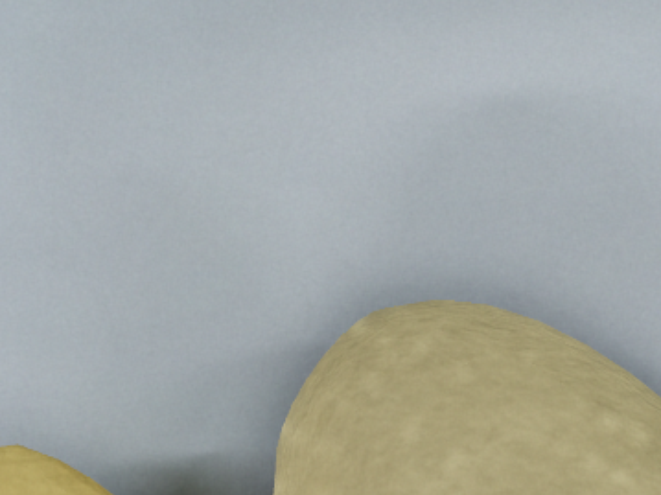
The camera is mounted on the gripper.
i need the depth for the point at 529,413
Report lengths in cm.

6.8

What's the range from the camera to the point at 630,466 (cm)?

6.6

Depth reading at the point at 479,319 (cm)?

7.6

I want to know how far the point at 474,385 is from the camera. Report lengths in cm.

7.0

